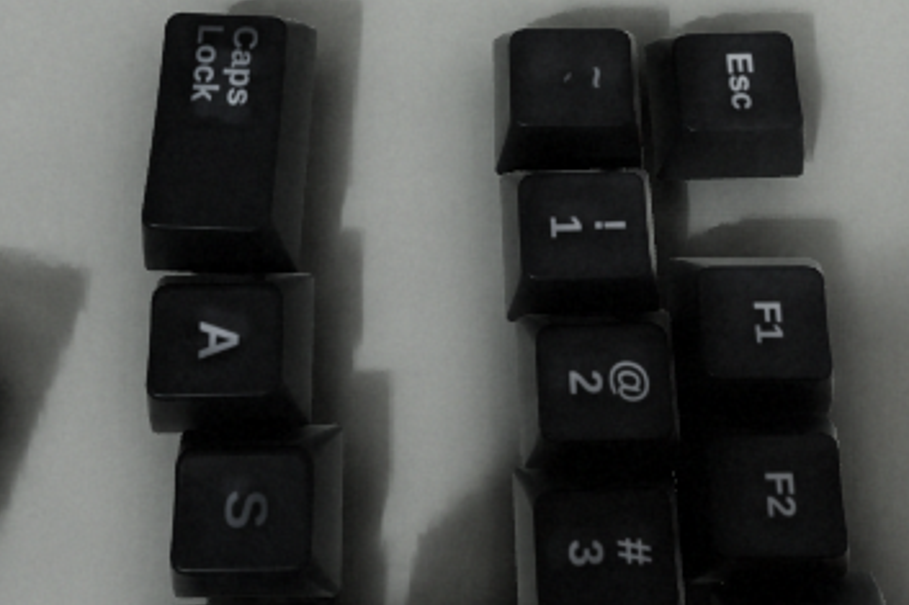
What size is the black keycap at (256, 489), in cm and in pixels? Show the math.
True size ≈ 1.8 cm
Endpoints: (256, 428), (256, 597)
Size in pixels = 597 - 428 = 169 px
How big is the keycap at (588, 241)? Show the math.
True size ≈ 1.8 cm
Endpoints: (502, 246), (653, 239)
Size in pixels = √((653 - 502)² + (246 - 239)²) = 151 px
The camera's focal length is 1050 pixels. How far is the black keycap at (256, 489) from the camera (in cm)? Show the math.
Distance = focal length × true size / size in pixels = 1050 × 1.8 / 169 = 11.2 cm
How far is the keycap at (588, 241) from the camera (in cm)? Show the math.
Distance = focal length × true size / size in pixels = 1050 × 1.8 / 151 = 12.5 cm
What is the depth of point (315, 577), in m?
0.110
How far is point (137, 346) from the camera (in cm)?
12.8
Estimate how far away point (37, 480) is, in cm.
12.3
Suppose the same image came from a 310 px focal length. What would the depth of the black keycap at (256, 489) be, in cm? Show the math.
Distance = focal length × true size / size in pixels = 310 × 1.8 / 169 = 3.3 cm
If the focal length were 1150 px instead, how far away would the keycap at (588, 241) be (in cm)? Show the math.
Distance = focal length × true size / size in pixels = 1150 × 1.8 / 151 = 13.7 cm
